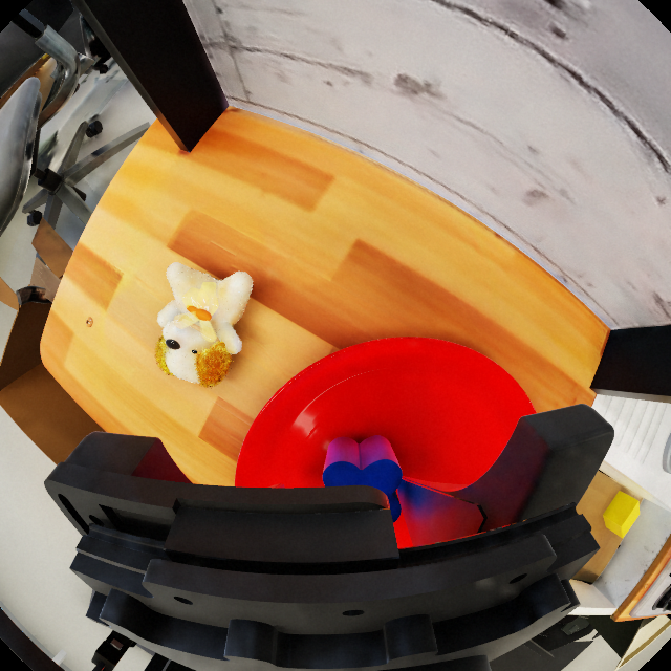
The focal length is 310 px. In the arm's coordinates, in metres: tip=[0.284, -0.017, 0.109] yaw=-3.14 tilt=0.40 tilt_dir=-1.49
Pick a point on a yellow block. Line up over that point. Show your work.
Yellow block: at (619, 516)
Spot straight below the gripper: (342, 474)
Gap right in the picture ≈ 0.340 m
Gap up in the picture ≈ -0.165 m
Picture right, in the arm's axes = (cos(yaw), sin(yaw)) = (cos(-3.14), sin(-3.14)) = (-1.000, -0.002)
Picture up, in the arm's axes = (-sin(yaw), cos(yaw)) = (0.002, -1.000)
Move = gap right × picture right + gap up × picture up = 0.340 × (-1.000, -0.002) + (-0.165) × (0.002, -1.000) = (-0.340, 0.164) m
New position = tip + move = (0.284, -0.017) + (-0.340, 0.164) = (-0.056, 0.147) m
Length of the move = √((-0.340)² + 0.164²) = 0.377 m
Already lined up (within 0.02 m)? 0.377 ≥ 0.02, so no
